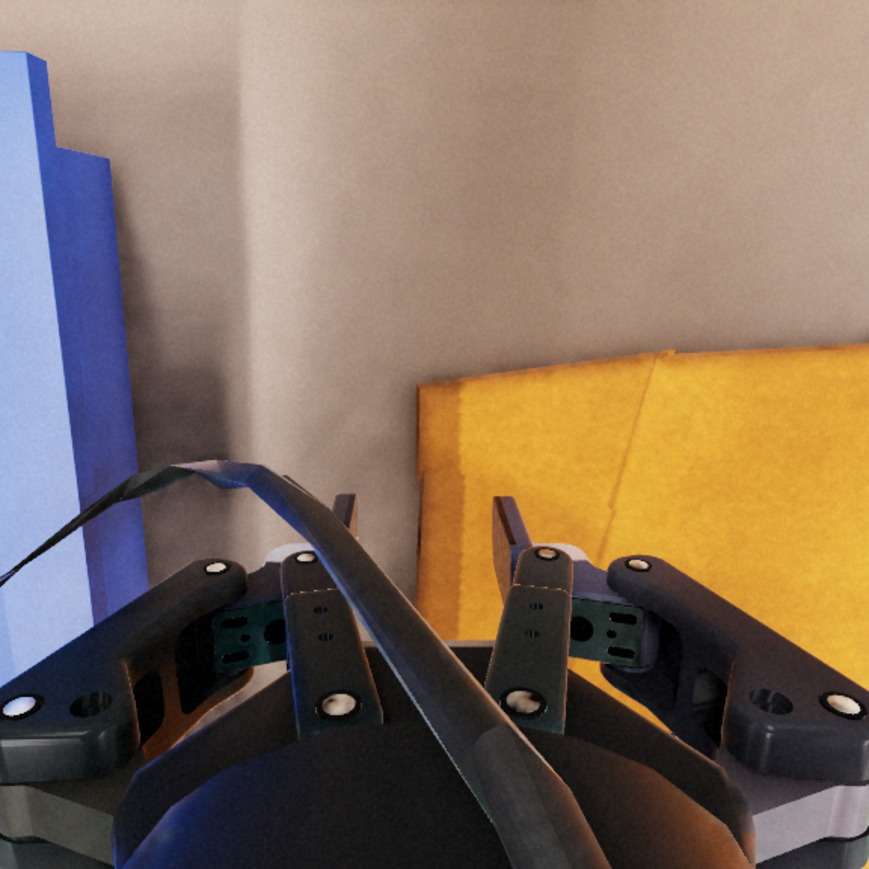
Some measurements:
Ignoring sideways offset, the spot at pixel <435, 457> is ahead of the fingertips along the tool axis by 3.3 centimeters.
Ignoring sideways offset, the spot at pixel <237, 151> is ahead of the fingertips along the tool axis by 3.8 centimeters.
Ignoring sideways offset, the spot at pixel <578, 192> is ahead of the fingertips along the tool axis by 3.7 centimeters.
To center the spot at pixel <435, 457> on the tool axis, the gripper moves 0.4 centimeters right and 1.0 centimeters up.
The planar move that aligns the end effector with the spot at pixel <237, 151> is 5.6 centimeters left and 10.4 centimeters up.
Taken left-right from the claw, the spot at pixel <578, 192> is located 4.7 centimeters right.
